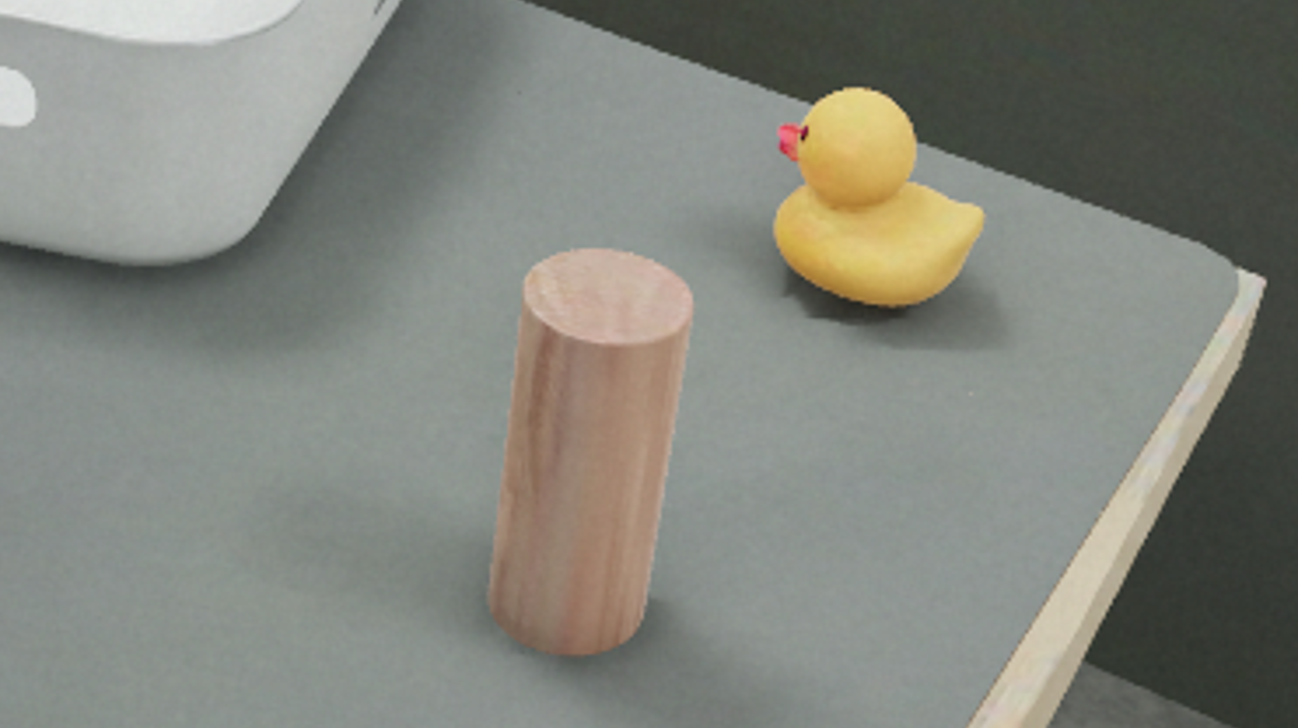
Would a ruler show the reddish brown wooden cylinder as wider than 2.9 centimetres?
A. Yes
B. No
Answer: A
The reddish brown wooden cylinder length?
A. 3.3 centimetres
B. 11.2 centimetres
C. 6.0 centimetres
D. 20.7 centimetres
Answer: B
Which is closer to where the photo was taken from, the reddish brown wooden cylinder or the yellow rubber duck?
A. the reddish brown wooden cylinder
B. the yellow rubber duck
Answer: A
